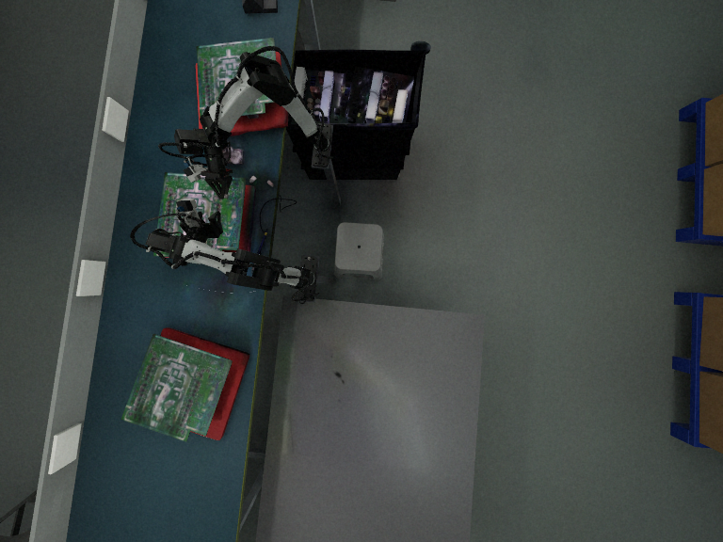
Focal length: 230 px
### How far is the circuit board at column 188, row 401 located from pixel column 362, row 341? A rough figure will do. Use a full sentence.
The actual distance between the circuit board at column 188, row 401 and pixel column 362, row 341 is close to 3 ft.

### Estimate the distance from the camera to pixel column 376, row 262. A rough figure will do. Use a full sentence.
The distance from the camera to pixel column 376, row 262 is 4 ft.

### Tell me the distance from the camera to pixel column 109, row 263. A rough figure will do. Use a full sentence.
From where the picture was taken, pixel column 109, row 263 is about 3 ft away.

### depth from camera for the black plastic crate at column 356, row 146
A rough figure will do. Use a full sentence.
From the look of it, the black plastic crate at column 356, row 146 is 5 ft from the camera.

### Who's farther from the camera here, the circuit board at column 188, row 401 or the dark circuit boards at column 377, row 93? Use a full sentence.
When the circuit board at column 188, row 401 and the dark circuit boards at column 377, row 93 are compared by camera distance, the farther is the dark circuit boards.

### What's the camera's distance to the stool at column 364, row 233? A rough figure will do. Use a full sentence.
The stool at column 364, row 233 appears at a camera distance of 4 ft.

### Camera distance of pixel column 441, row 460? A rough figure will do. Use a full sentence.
The scene depth at pixel column 441, row 460 is 4 ft.

